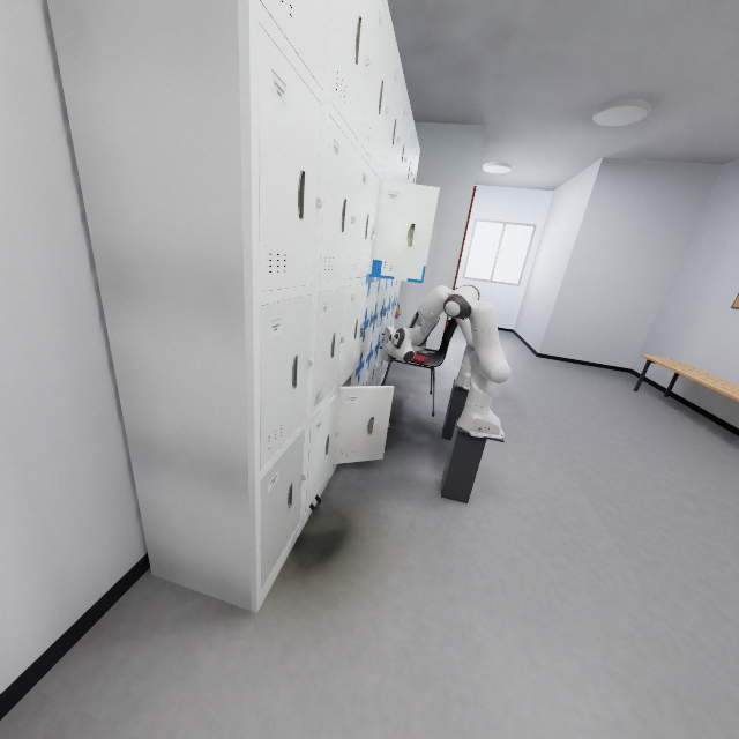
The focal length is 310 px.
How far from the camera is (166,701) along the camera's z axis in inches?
31.82

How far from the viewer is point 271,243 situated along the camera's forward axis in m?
0.694

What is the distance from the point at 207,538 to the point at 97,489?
342 millimetres

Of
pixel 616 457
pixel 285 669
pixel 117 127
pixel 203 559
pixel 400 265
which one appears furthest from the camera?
pixel 616 457

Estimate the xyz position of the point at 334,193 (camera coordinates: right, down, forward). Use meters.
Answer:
(-0.114, -0.568, 0.986)

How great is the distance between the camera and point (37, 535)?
757mm

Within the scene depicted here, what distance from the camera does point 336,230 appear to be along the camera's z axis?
106.7cm

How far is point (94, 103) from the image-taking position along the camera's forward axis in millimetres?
610

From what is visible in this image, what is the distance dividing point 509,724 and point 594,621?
528 millimetres

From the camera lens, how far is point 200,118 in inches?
22.52

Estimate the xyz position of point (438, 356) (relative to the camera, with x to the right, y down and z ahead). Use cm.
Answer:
(59.2, -11.4, 263.7)

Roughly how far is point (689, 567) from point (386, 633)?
1.474 m

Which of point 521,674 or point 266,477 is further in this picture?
point 521,674

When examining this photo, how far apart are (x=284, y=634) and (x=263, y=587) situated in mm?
152

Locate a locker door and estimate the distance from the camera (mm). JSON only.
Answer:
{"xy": [286, 223], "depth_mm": 741}

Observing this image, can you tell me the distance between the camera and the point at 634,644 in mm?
1073

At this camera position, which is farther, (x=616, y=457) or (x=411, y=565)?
(x=616, y=457)

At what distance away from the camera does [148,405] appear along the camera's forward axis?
838 mm
